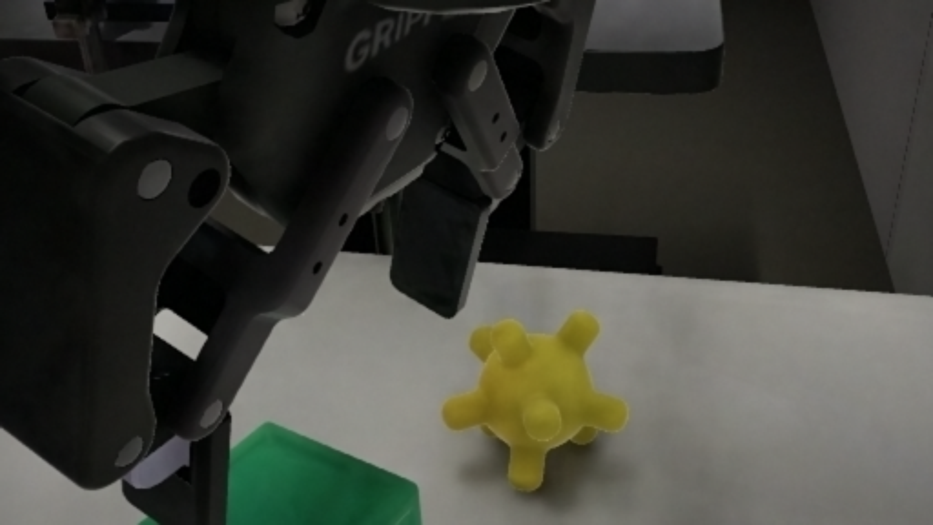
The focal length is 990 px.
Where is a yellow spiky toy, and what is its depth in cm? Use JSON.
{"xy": [518, 385], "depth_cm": 39.3}
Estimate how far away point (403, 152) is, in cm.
18.6
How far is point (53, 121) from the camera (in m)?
0.12
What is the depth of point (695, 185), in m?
2.09
